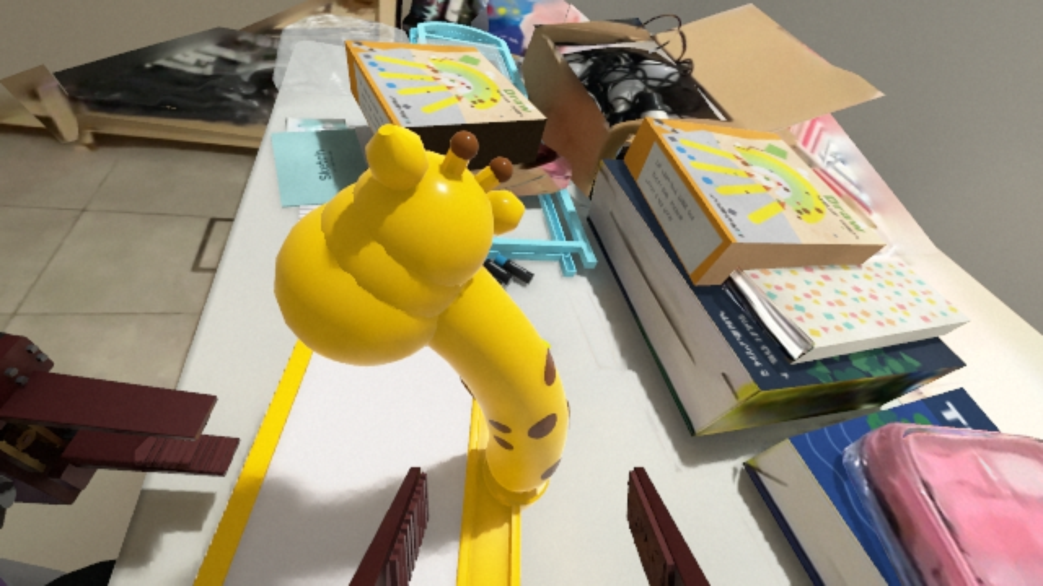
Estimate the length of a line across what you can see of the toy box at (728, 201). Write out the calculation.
Real size ≈ 22.3 cm
Edges: (645, 117), (792, 266)
Size in the image = sqrt((792 - 645)^2 + (266 - 117)^2) = 209 px
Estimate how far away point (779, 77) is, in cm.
57.9
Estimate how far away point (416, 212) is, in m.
0.105
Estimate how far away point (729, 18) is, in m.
0.681
